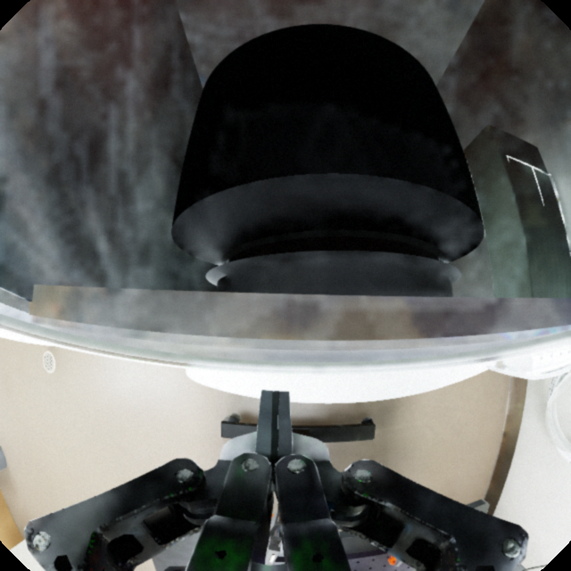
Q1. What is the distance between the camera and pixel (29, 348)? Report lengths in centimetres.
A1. 102.5 cm

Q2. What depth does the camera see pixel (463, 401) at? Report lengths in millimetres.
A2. 1002 mm

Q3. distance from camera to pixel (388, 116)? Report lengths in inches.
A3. 9.9 in

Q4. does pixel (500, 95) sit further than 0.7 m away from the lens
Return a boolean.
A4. false

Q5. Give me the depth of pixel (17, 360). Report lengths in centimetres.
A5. 101.0 cm

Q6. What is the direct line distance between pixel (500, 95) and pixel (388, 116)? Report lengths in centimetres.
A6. 34.9 cm

